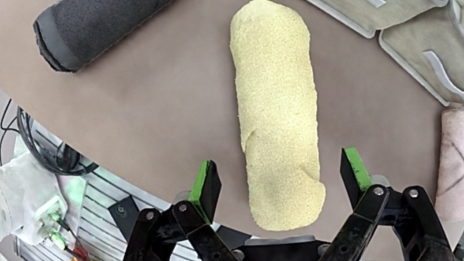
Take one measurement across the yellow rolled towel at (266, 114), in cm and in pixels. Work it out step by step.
Physical span ≈ 7.6 cm
Edge pixels: (238, 118), (316, 109)
Span in pixels = √((316 − 238)² + (118 − 109)²) = 79 px
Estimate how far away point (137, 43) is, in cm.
24.1
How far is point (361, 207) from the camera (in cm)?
9.2
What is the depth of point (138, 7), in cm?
19.5
